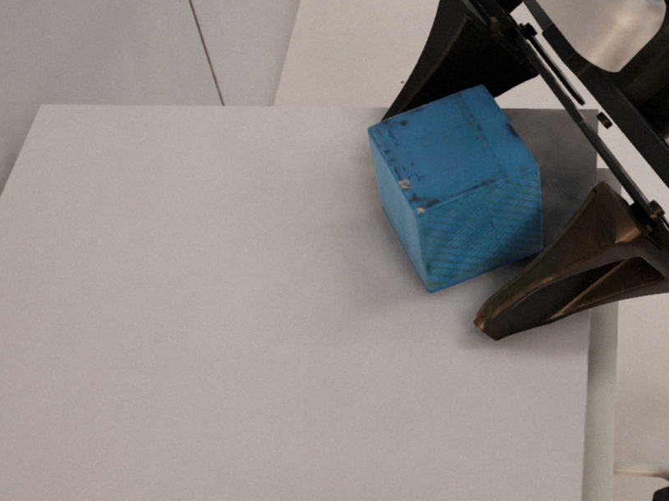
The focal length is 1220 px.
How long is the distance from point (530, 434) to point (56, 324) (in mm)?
196

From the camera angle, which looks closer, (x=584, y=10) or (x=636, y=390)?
(x=584, y=10)

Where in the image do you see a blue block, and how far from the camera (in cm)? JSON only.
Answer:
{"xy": [446, 225], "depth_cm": 45.0}

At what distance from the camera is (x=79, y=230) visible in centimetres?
52.9

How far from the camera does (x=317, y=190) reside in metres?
0.522

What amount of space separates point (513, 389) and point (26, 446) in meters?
0.183

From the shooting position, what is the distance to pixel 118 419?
1.523ft

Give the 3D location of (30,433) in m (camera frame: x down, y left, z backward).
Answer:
(0.069, 0.115, -0.467)

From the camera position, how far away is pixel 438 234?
1.483 ft

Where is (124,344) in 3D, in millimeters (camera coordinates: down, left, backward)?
(37, 83, -486)

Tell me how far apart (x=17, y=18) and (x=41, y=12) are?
27 millimetres

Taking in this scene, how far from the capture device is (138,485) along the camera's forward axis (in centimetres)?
44.5

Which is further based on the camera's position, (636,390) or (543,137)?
(636,390)

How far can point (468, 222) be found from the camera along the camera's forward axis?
45.3 cm

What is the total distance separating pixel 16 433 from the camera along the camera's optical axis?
1.534ft

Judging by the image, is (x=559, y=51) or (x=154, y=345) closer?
(x=559, y=51)

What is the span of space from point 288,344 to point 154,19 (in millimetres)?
378

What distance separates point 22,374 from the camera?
0.485m
